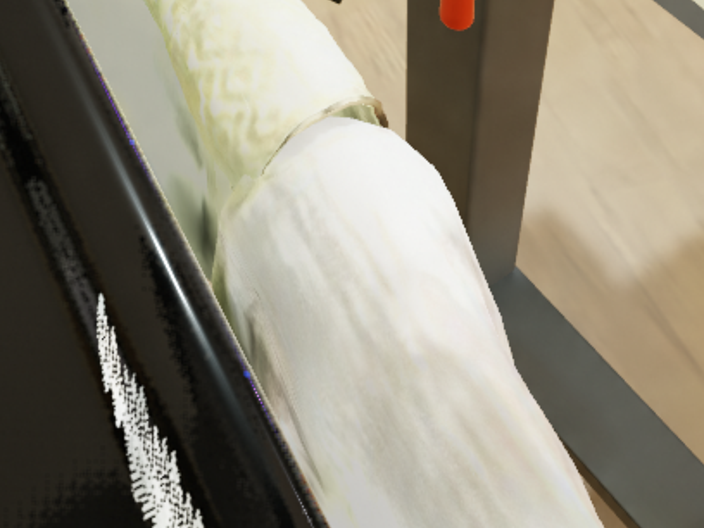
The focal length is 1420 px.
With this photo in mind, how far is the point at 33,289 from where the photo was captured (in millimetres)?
306

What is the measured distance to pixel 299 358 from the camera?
39.0cm

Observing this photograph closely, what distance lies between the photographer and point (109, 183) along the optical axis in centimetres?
31.1

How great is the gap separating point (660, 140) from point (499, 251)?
0.310m

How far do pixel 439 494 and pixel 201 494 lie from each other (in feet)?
0.307

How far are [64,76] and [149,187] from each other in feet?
0.122

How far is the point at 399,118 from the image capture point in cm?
143.3

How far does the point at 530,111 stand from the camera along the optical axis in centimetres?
102.1

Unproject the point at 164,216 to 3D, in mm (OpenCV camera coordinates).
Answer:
(-41, -10, 309)

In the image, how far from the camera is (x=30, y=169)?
0.317 meters

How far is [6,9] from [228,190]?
7.62 inches

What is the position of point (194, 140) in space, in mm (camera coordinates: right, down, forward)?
(-61, -48, 549)

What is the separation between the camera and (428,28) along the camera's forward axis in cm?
95.8

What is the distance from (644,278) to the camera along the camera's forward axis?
133.8cm

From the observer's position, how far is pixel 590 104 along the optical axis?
143.6cm

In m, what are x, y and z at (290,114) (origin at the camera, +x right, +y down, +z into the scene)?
(-0.017, -0.042, 0.397)

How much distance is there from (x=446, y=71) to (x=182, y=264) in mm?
692

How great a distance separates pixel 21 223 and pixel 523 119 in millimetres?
741
